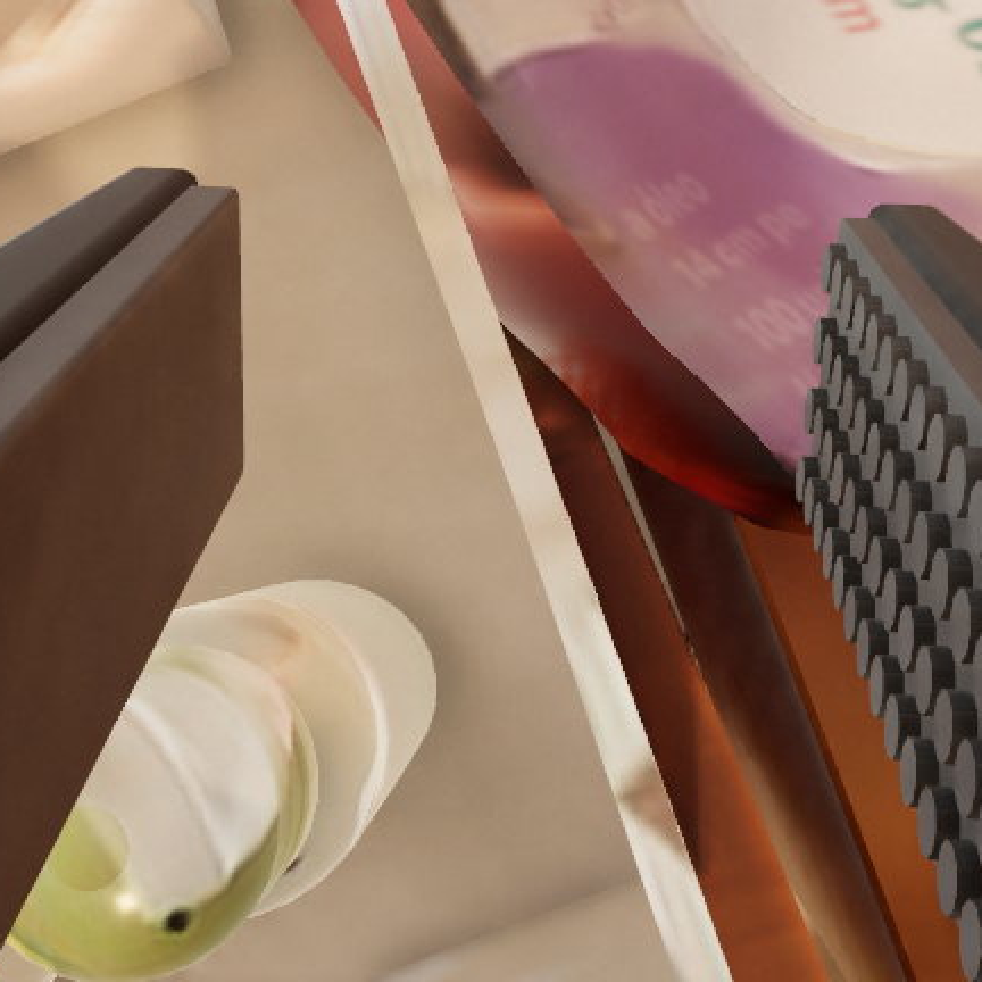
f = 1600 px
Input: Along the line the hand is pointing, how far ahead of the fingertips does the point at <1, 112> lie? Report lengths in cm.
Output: 14.3cm
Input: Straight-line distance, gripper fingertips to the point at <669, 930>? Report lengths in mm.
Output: 72mm
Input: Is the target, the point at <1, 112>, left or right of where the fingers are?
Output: left
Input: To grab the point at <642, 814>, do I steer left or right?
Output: right
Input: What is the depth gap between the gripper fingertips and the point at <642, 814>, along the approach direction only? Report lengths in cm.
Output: 3.3cm
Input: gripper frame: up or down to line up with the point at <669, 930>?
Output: down
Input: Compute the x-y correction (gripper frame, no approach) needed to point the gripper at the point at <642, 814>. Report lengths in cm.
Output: right by 1.2cm; down by 5.9cm
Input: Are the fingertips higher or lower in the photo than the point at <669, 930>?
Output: higher
